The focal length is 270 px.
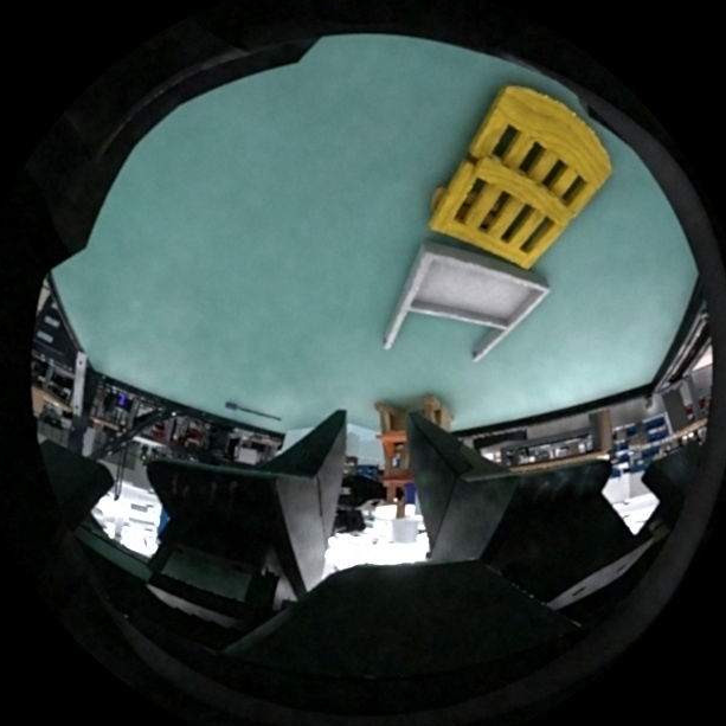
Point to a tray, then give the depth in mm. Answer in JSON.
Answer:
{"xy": [492, 303], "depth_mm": 179}

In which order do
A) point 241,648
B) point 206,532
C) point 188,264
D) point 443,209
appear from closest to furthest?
point 241,648
point 206,532
point 443,209
point 188,264

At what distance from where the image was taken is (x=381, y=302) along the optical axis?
197 mm

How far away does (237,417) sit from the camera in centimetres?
59.3

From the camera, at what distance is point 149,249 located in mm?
140

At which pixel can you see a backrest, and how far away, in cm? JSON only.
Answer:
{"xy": [495, 173], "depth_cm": 8.7}

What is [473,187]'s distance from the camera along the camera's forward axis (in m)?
0.11

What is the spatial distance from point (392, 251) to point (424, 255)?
0.02 metres

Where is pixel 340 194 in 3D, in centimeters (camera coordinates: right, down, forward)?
(-1.1, -8.5, 11.8)

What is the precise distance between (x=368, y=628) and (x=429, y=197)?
0.15 meters

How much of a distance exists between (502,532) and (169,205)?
20.4cm

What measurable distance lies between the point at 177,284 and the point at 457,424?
520 mm

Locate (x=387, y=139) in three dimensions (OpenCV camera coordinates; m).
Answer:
(0.011, -0.098, 0.089)

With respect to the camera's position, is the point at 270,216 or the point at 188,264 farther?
the point at 188,264

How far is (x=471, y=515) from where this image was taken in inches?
1.93

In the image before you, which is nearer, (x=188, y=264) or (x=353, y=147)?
(x=353, y=147)

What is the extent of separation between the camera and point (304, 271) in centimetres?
17.1

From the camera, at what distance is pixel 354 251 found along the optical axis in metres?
0.15

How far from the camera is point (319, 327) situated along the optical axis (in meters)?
0.23
